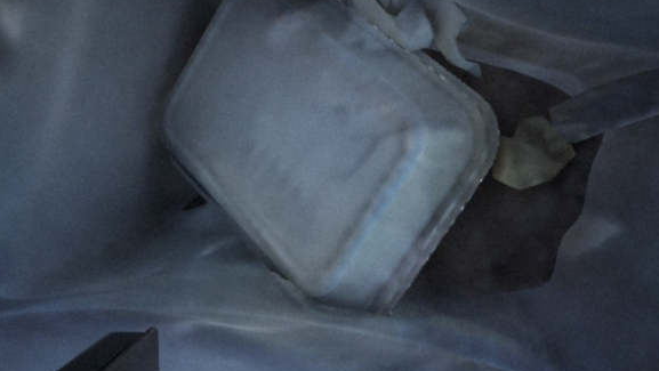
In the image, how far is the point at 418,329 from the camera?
18.36 inches

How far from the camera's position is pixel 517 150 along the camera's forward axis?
449 millimetres

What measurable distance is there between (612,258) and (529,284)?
2.77 inches

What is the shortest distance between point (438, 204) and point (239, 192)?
0.128m

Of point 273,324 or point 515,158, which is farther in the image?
point 515,158

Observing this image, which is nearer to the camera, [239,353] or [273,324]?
[239,353]

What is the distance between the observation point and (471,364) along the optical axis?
0.296 metres

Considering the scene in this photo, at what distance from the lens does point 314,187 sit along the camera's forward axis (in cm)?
47.9

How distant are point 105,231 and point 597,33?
0.344 m

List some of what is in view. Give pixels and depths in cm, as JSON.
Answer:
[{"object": "used tissue", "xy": [440, 22], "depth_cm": 47.8}]

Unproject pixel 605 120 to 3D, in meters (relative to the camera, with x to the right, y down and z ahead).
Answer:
(0.142, -0.033, 0.414)

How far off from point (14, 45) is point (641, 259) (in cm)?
30.6

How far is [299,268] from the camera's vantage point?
478 mm

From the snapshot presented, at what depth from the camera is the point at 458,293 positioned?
0.558 metres

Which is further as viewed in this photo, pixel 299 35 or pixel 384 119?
pixel 299 35

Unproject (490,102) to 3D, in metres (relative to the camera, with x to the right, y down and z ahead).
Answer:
(0.098, -0.051, 0.495)

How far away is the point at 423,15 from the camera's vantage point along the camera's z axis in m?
0.477

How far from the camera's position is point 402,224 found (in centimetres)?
45.8
